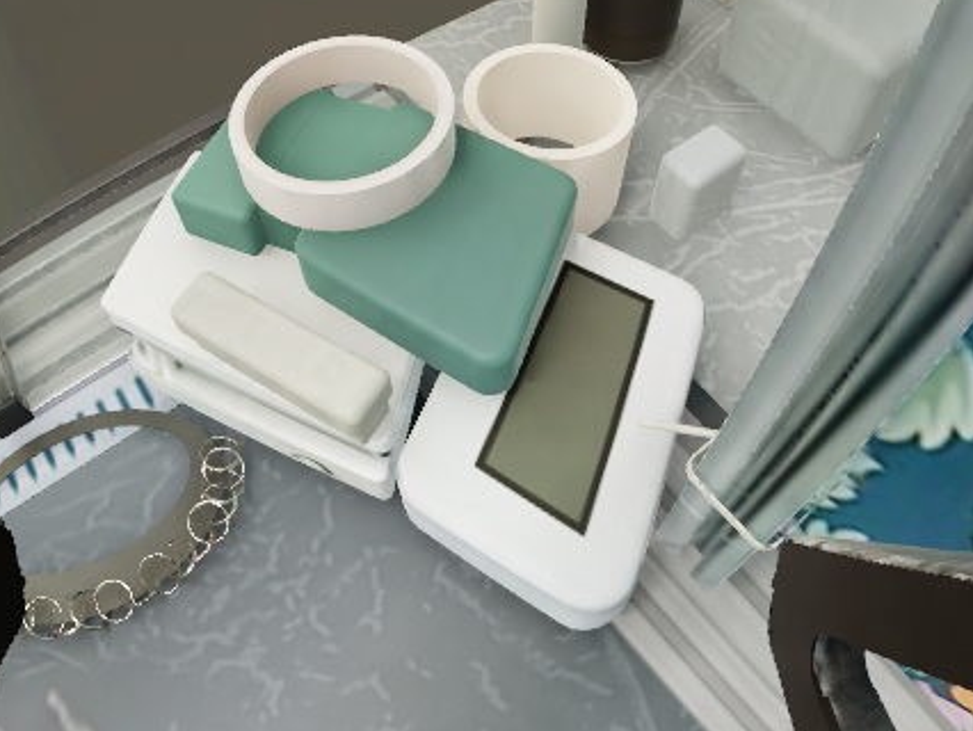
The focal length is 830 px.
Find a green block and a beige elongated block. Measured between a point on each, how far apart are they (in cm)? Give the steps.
Green block: pixel (473, 307), depth ≈ 29.0 cm
Beige elongated block: pixel (298, 371), depth ≈ 27.4 cm
Difference in the image plane ≈ 6.3 cm
Depth difference = 29.0 - 27.4 = 1.6 cm
Total distance = √(difference in the image plane² + depth difference²) = √(6.3² + 1.6²) = 6.5 cm
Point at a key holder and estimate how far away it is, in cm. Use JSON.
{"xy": [60, 599], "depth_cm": 28.7}
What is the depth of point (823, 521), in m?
0.28
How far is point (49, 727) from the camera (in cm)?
25.8
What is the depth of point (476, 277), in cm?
29.8
